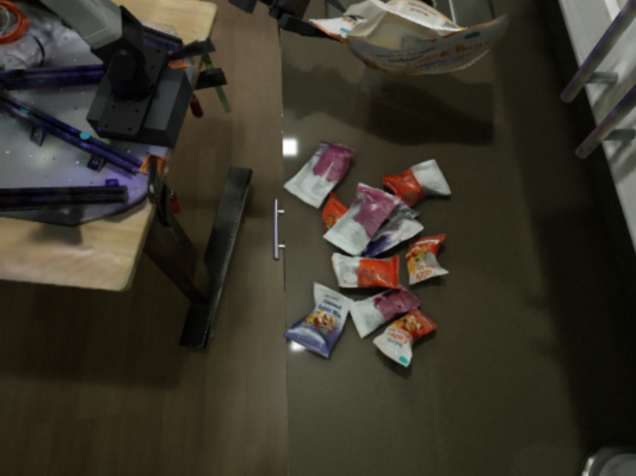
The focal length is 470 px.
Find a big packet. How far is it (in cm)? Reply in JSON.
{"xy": [366, 37], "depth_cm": 90.3}
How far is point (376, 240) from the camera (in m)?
0.805
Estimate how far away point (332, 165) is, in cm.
84.4
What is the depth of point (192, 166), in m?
1.854
